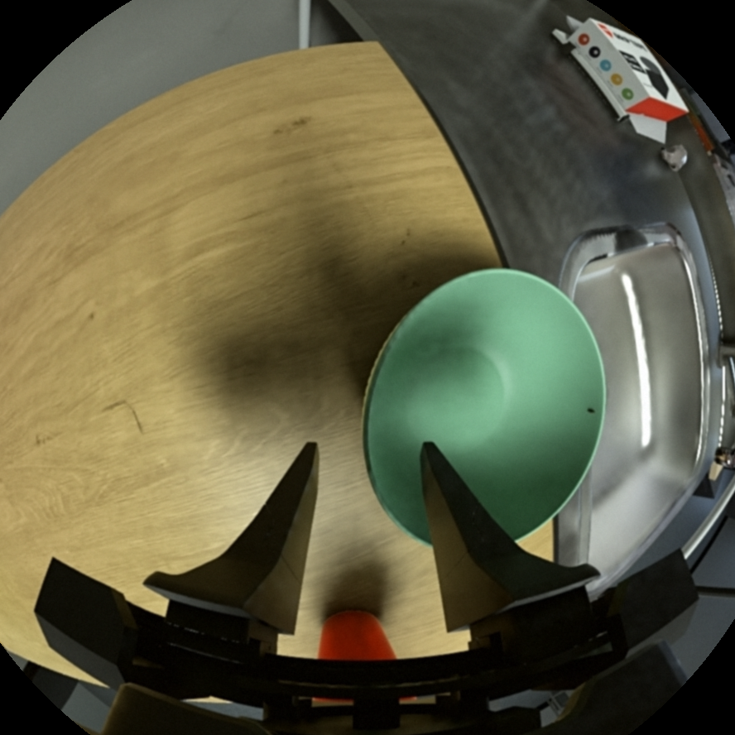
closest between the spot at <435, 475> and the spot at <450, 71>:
the spot at <435, 475>
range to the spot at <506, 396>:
0.202 metres
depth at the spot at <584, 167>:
0.225 metres
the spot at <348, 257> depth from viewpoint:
0.186 metres
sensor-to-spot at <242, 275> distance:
0.176 metres
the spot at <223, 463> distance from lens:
0.180 metres
